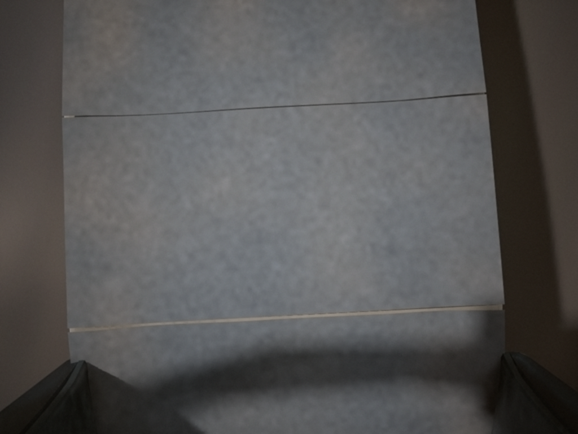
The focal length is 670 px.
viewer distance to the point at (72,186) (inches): 3.8
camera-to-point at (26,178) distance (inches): 6.3
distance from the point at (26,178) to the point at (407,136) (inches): 4.0
